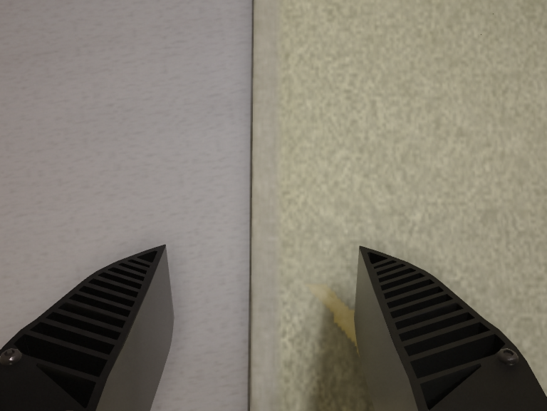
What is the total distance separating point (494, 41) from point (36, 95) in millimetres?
140

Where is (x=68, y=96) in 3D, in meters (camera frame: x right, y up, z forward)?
(-0.063, 0.033, 0.176)

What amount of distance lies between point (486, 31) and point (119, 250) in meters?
0.127

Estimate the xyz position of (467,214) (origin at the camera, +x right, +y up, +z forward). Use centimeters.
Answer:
(5.6, -0.3, 16.6)

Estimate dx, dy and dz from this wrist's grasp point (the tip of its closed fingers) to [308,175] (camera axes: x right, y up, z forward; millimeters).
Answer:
(13, 29, 14)

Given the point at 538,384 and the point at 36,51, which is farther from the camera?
the point at 36,51

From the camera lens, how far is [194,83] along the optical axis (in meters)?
0.176

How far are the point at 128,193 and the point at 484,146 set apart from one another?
106mm

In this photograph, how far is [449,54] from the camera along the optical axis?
173 millimetres

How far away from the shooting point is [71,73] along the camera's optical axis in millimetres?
177

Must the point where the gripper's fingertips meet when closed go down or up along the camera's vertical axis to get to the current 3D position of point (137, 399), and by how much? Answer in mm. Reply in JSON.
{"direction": "down", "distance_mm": 21}

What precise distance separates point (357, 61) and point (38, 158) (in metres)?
0.100

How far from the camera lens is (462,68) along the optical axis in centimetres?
17.2

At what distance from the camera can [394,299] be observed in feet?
0.408

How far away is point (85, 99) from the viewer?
176mm

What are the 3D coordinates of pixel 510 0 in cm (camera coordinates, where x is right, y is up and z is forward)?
(7.2, 6.2, 17.5)

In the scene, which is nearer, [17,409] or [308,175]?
[17,409]

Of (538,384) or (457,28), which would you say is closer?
(538,384)

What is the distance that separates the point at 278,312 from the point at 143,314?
0.162 ft

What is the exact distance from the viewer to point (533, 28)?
17.3 cm

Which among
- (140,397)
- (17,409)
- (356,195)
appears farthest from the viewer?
(356,195)

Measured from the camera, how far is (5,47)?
7.00 inches

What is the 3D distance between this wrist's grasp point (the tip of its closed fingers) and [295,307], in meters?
0.015

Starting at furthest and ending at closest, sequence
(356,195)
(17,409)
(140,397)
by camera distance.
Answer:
(356,195)
(140,397)
(17,409)

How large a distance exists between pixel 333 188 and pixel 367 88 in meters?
0.032

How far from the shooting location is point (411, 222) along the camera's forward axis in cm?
16.6

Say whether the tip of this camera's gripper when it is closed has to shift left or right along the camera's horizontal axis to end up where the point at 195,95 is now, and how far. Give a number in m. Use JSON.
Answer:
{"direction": "left", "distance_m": 0.021}
